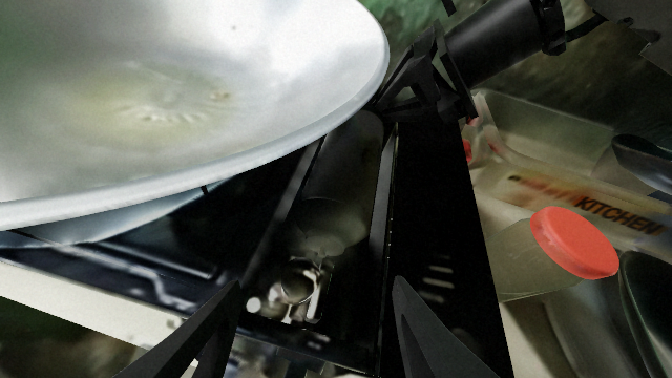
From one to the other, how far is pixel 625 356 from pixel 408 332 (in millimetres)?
307

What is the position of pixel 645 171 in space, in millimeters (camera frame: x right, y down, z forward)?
(383, -21, 268)

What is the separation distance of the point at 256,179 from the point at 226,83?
0.117 meters

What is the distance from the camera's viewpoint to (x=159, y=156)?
0.138 metres

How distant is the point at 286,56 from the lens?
0.724 feet

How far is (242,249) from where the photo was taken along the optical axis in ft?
0.471

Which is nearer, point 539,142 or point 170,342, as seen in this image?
point 170,342

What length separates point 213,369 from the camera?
0.084 m

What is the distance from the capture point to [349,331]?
170 millimetres

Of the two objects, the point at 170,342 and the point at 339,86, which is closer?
the point at 170,342

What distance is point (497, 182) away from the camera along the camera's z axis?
0.291 meters

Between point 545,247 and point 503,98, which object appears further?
point 503,98

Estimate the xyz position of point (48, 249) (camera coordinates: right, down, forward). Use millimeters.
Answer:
(-163, 34, 123)

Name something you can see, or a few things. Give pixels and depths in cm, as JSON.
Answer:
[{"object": "grey gas canister", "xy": [334, 217], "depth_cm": 16.1}]

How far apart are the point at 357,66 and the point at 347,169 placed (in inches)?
3.01

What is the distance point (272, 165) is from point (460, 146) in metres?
0.175

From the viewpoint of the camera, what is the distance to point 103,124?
15.8 centimetres

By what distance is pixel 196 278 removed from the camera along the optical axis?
0.124 metres
